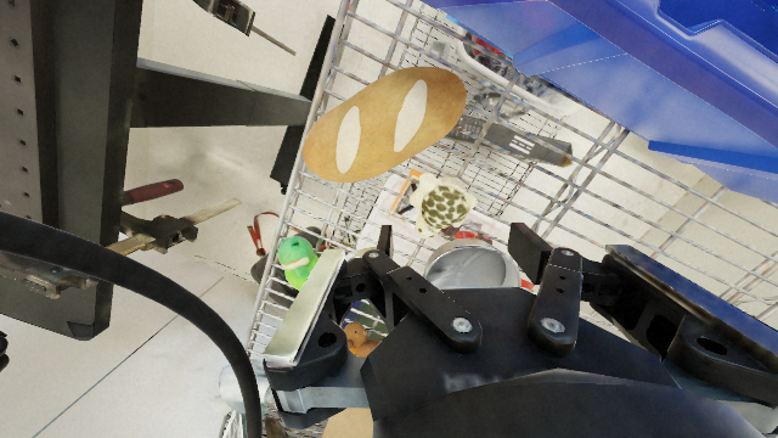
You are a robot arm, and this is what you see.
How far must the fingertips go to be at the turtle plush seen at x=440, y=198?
4.5 centimetres
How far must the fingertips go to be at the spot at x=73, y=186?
33.9 centimetres
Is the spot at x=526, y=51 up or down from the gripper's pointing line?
up
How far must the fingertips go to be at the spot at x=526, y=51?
13.0 centimetres
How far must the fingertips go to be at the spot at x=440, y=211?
4.4 centimetres
